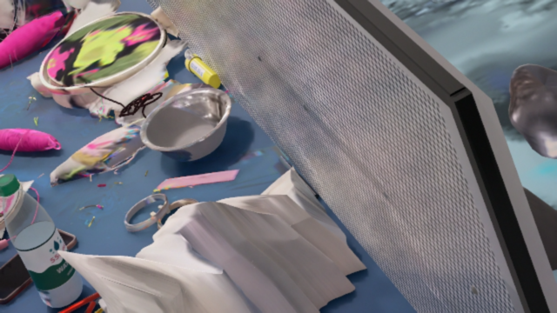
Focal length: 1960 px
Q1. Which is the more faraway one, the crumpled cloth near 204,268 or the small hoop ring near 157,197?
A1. The small hoop ring.

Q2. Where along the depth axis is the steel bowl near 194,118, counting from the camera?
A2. 3.22 m.

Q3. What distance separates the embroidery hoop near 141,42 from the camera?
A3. 3.45 m.

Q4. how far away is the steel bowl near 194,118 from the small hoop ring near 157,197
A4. 0.21 m.

